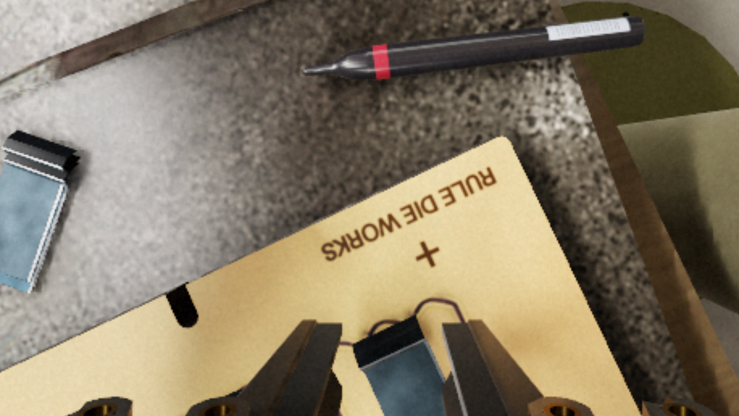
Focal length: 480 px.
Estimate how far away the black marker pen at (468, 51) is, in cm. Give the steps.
Physical size ≈ 12.4 cm
Edges: (302, 71), (645, 31)
Size in pixels = √((645 − 302)² + (71 − 31)²) = 345 px
Depth = focal length × physical size ÷ size in pixels = 480 × 12.4 ÷ 345 = 17.3 cm
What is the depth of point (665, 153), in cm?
37.3
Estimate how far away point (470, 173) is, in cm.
16.4
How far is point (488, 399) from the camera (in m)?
0.095
